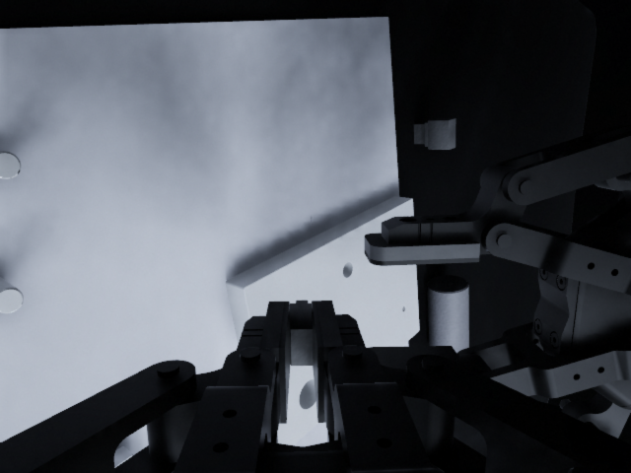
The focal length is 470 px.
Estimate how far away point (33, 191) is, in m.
0.158
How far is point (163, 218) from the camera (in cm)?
19.5
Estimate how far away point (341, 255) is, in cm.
26.5
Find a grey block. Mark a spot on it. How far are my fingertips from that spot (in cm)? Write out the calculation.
Where the fingertips would meet: pixel (301, 337), depth ≈ 15.2 cm
Grey block: pixel (434, 131), depth ≈ 32.7 cm
Ahead = object depth - fingertip depth = 32.7 - 15.2 = 17.5 cm
Right of the fingertips ≈ 8.8 cm
Down from the fingertips ≈ -10.6 cm
Distance = √(ahead² + right² + down²) = √(17.5² + 8.8² + (-10.6)²) = 22.3 cm
